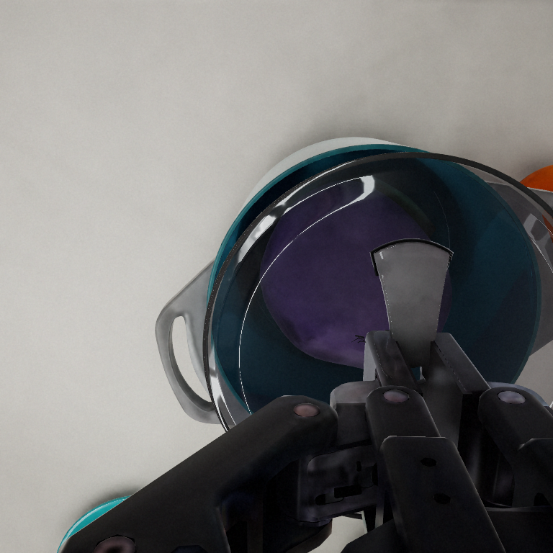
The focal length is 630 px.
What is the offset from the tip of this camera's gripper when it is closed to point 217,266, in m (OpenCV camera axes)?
(-0.055, -0.027, 0.038)

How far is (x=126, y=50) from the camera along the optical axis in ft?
0.88

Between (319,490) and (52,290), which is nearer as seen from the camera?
(319,490)

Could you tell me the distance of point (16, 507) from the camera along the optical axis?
0.33m

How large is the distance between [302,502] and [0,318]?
0.752 feet

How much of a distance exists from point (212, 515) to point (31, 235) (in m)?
0.23

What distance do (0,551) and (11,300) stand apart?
5.67 inches

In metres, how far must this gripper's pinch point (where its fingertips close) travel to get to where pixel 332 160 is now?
0.13

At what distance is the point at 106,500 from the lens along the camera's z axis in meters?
0.33

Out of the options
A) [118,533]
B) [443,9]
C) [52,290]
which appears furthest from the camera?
[52,290]

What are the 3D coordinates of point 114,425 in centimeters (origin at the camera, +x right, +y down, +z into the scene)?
(-8.2, 7.5, 31.8)

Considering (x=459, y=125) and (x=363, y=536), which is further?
(x=459, y=125)

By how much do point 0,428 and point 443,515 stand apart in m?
0.29

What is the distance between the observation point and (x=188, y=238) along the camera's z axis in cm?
29.1

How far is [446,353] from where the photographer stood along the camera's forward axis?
153 mm

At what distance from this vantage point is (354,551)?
0.09m

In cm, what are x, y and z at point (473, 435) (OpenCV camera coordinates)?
(4.1, 3.3, 13.3)

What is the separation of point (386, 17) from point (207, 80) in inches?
3.13

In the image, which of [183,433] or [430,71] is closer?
[430,71]

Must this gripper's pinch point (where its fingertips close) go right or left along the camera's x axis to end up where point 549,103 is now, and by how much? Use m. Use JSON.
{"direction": "right", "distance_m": 0.082}

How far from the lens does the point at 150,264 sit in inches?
11.58

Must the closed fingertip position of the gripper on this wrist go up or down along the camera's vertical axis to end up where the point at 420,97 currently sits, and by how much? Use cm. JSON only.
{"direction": "up", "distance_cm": 10.1}

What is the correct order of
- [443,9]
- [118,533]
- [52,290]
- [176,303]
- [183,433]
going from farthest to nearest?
[183,433] > [52,290] > [443,9] > [176,303] > [118,533]

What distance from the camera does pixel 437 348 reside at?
15.7 cm

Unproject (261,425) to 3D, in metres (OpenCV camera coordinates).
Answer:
(-0.003, 0.027, 0.115)

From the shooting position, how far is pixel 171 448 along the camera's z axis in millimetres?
322
